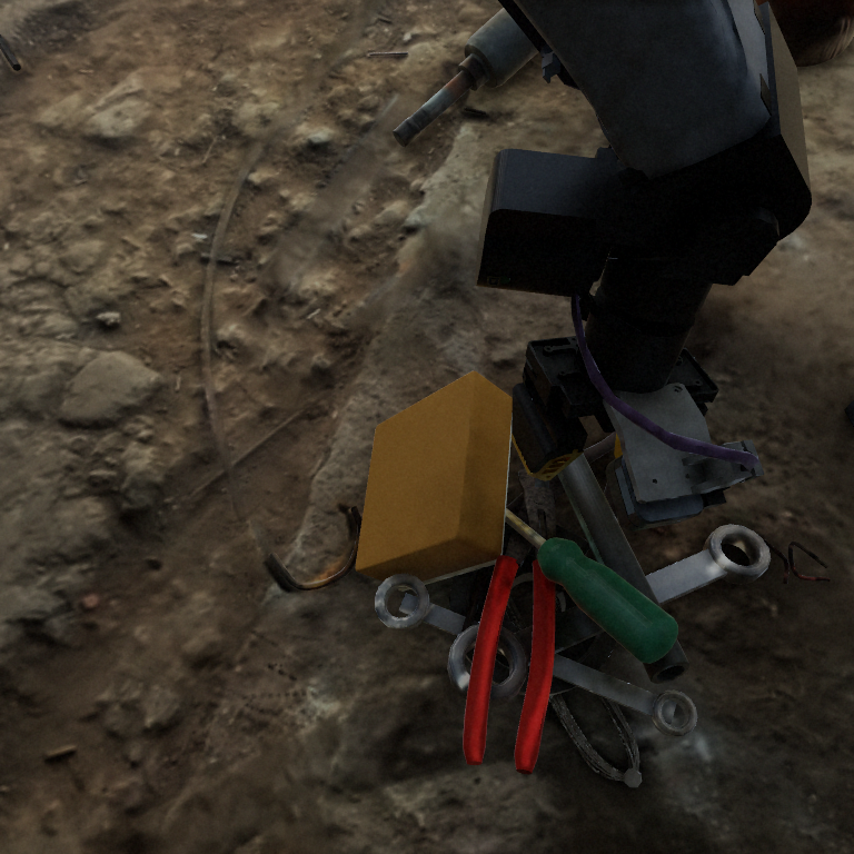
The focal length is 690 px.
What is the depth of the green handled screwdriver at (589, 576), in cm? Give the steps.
Real size: about 2.9 cm
Endpoints: (571, 598), (601, 563)
Apparent size = sqrt((601 - 571)^2 + (598 - 563)^2) = 46 px
Depth = focal length * real size / apparent size = 690 * 2.9 / 46 = 43.5 cm
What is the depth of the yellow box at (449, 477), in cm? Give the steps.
Real size: about 11.2 cm
Endpoints: (369, 471), (508, 482)
Apparent size = sqrt((508 - 369)^2 + (482 - 471)^2) = 139 px
Depth = focal length * real size / apparent size = 690 * 11.2 / 139 = 55.6 cm
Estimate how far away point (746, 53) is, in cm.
23.4
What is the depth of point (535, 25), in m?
0.229
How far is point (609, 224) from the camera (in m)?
0.319
